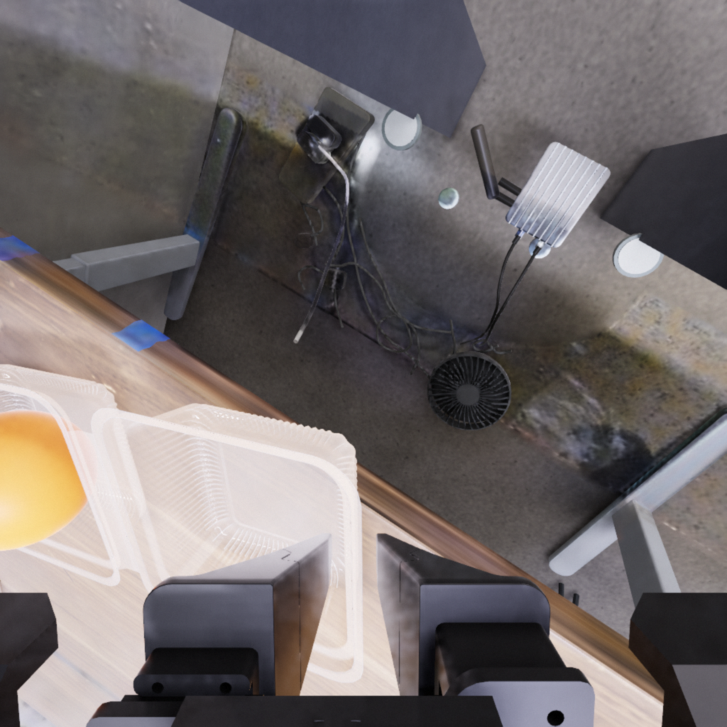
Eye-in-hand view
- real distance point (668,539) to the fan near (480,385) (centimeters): 67.5
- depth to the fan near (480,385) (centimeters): 100.3
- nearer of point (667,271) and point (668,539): point (667,271)
